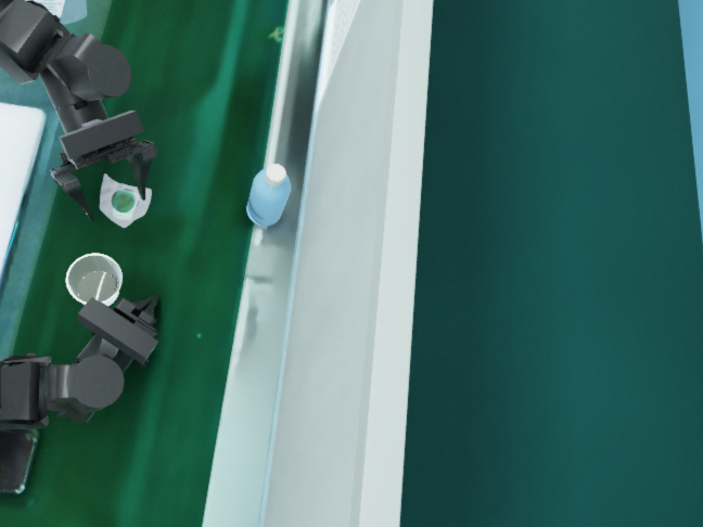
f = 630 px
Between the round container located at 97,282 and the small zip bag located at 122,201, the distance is 130 millimetres.
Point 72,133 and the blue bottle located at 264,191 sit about 265 millimetres from each other.
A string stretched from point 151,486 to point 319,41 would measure 765 millimetres.
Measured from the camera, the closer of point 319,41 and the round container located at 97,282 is the round container located at 97,282.
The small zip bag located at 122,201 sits 903 millimetres from the camera.
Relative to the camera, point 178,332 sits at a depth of 867 millimetres.
